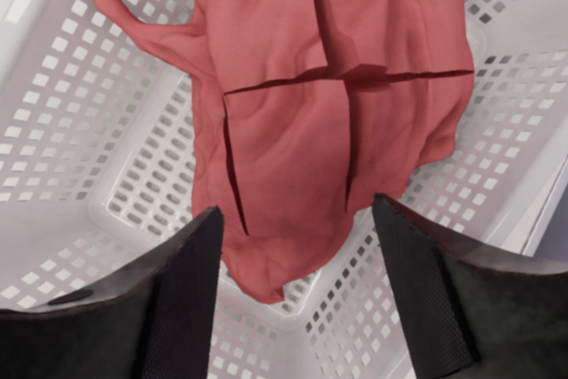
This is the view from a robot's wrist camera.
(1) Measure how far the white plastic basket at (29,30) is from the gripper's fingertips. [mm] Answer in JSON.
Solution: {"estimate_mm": 149}
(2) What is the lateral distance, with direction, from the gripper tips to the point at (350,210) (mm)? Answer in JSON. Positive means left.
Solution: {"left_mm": -33}
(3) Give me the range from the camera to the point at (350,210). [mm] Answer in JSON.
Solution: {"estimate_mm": 223}
